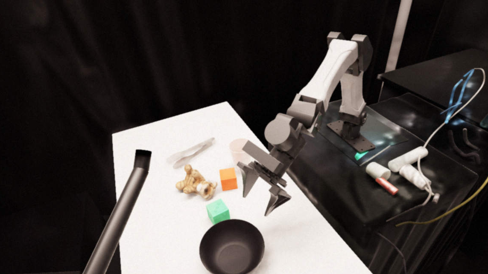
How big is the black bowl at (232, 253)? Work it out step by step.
True size ≈ 16.9 cm
Edge pixels: (209, 272), (255, 226)
Size in pixels = √((255 - 209)² + (272 - 226)²) = 65 px
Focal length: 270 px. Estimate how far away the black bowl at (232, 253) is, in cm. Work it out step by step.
Distance = focal length · true size / size in pixels = 270 · 16.9 / 65 = 70.2 cm
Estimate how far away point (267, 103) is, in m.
1.795
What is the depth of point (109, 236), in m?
0.233
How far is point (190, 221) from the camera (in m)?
0.873
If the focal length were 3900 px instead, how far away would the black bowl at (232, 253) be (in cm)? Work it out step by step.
Distance = focal length · true size / size in pixels = 3900 · 16.9 / 65 = 1014.0 cm
